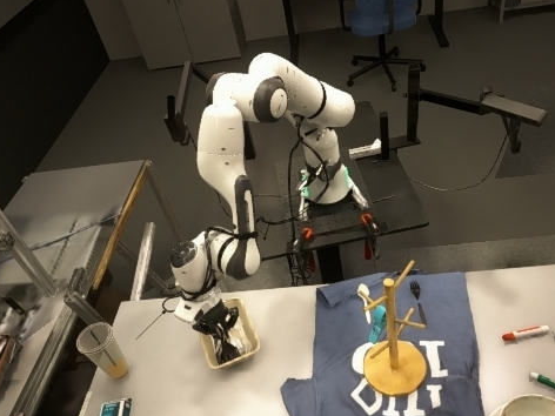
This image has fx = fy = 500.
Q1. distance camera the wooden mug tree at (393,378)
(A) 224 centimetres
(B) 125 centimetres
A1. (B) 125 centimetres

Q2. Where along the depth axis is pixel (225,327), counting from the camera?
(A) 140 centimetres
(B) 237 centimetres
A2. (A) 140 centimetres

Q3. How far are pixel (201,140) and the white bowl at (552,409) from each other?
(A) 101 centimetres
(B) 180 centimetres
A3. (A) 101 centimetres

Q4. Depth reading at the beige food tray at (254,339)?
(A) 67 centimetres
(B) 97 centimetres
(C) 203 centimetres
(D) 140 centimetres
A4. (D) 140 centimetres

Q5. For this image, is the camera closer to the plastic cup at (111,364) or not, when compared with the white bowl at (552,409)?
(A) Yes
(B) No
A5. (B) No

